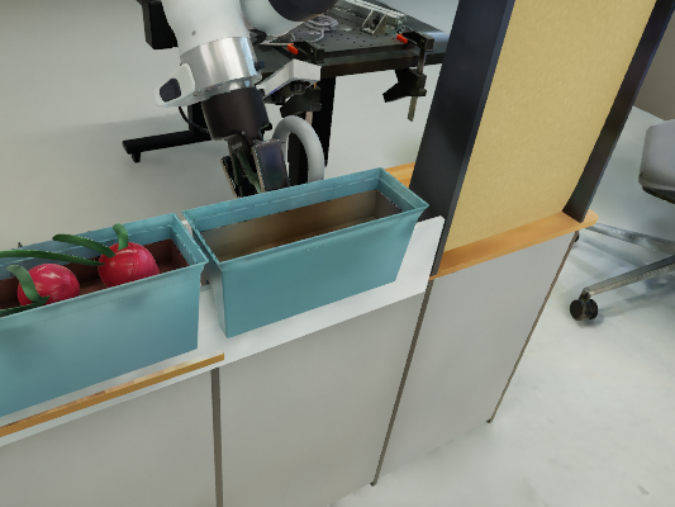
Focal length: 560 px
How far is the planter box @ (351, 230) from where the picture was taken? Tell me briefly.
I'd estimate 595 mm.
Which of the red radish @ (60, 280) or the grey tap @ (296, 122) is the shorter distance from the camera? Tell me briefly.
I'd say the red radish.
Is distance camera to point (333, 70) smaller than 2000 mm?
Yes
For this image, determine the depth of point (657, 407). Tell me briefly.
1422 mm from the camera.
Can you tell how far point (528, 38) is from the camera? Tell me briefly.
That's 684 mm.
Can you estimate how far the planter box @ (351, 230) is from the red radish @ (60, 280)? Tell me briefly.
~286 mm
